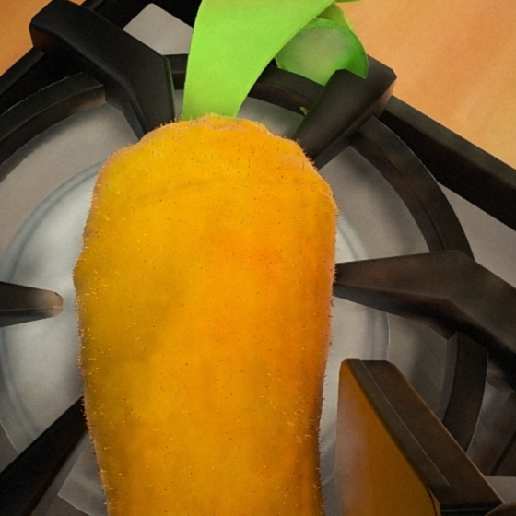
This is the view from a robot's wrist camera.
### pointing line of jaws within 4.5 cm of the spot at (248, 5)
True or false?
false

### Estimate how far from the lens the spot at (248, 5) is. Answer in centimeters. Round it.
about 12 cm

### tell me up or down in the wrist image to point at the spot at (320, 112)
up

